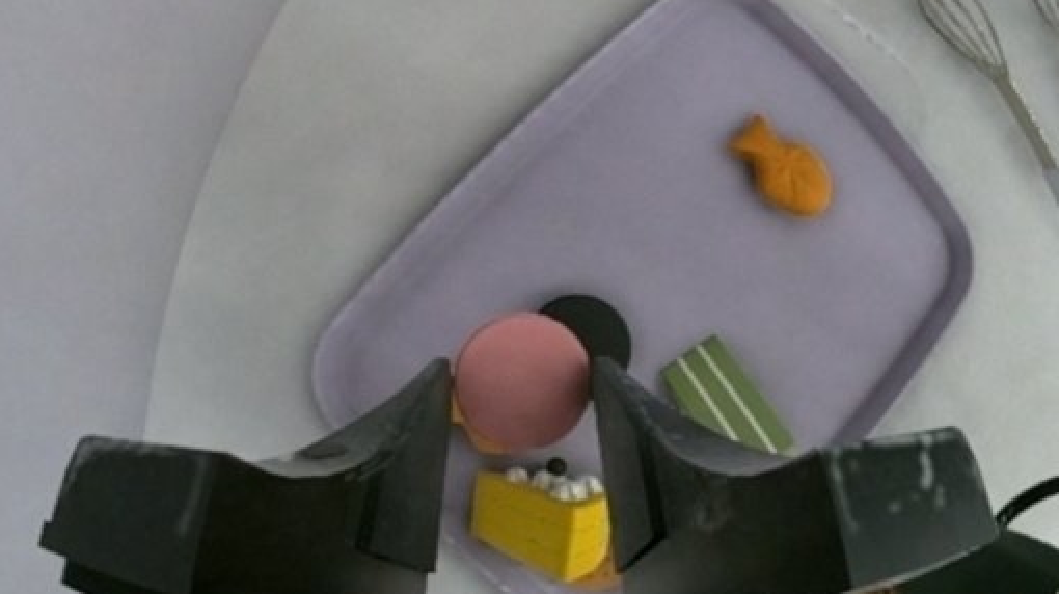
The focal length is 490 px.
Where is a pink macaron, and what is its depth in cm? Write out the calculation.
Pixel: (528, 370)
Endpoints: (452, 382), (591, 382)
Size in pixels = 591 - 452 = 139 px
True size ≈ 4.4 cm
Distance = focal length × true size / size in pixels = 490 × 4.4 / 139 = 15.5 cm
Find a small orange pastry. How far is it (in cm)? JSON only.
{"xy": [773, 165], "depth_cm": 19.1}
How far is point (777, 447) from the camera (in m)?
0.174
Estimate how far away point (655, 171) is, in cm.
21.0
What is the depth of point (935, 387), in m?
0.199
